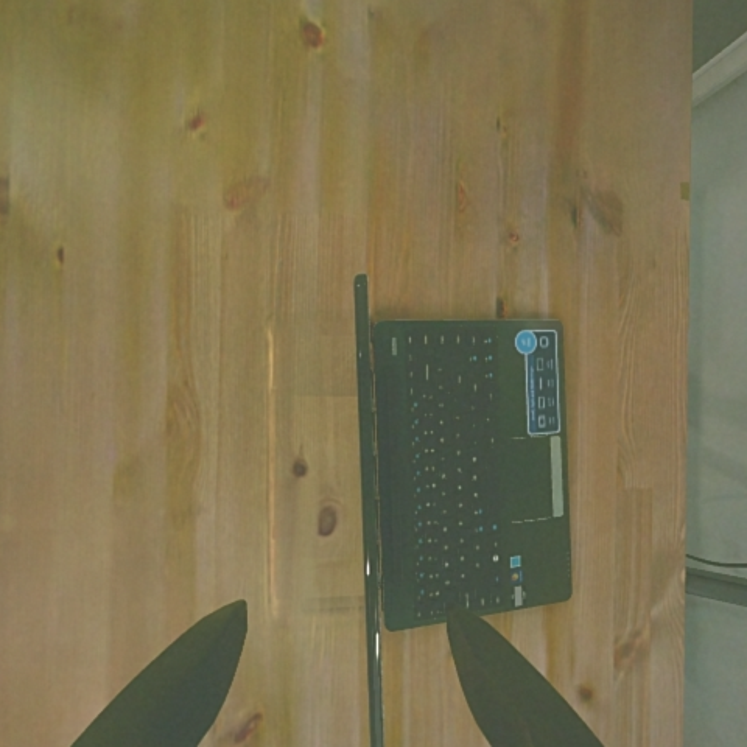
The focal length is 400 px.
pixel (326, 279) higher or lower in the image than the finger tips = Higher.
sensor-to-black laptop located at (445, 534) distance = 38.6 cm.
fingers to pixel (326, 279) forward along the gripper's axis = 23.2 cm.
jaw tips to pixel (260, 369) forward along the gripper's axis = 22.3 cm.
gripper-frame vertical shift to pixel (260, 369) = Up by 10.5 cm.
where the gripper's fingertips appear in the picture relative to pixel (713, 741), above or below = Above.
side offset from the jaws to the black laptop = Right by 8.7 cm.
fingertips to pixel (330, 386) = 24.9 cm.
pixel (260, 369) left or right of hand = Left.
